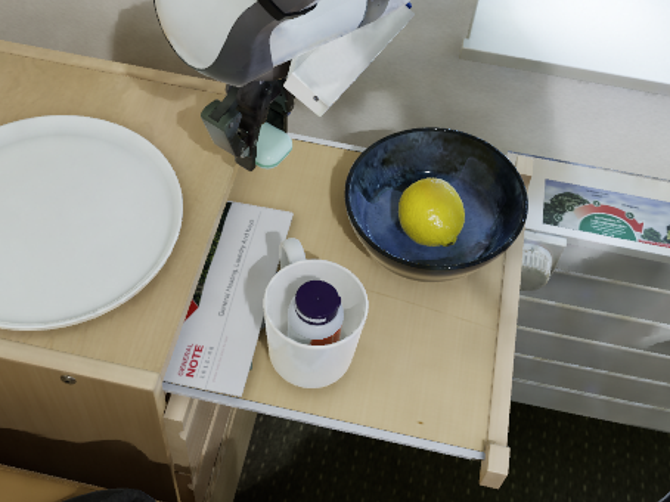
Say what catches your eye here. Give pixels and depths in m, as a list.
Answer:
- yellow lemon [424, 225]: 0.866 m
- white plate [87, 189]: 0.873 m

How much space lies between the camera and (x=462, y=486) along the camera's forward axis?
58.43 inches

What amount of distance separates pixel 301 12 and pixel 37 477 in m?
0.49

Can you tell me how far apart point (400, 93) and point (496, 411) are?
0.45 m

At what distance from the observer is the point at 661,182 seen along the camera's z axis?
1.11 metres

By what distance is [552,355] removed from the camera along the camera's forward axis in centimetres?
126.1

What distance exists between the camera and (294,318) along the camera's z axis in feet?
2.44

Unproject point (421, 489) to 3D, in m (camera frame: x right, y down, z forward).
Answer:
(0.149, 0.411, 1.476)

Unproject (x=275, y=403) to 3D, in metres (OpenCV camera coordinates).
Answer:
(-0.056, 0.143, 0.798)

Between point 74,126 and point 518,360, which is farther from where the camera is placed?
point 518,360

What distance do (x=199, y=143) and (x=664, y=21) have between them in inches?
22.78

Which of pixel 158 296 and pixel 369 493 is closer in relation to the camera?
pixel 158 296

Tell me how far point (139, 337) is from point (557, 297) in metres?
0.60

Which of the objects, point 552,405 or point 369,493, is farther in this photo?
point 369,493

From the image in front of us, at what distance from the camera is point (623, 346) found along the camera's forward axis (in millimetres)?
1207

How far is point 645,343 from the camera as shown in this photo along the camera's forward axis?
1.19 meters

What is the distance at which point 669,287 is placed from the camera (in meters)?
1.09

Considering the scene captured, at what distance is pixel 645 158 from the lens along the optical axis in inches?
42.96
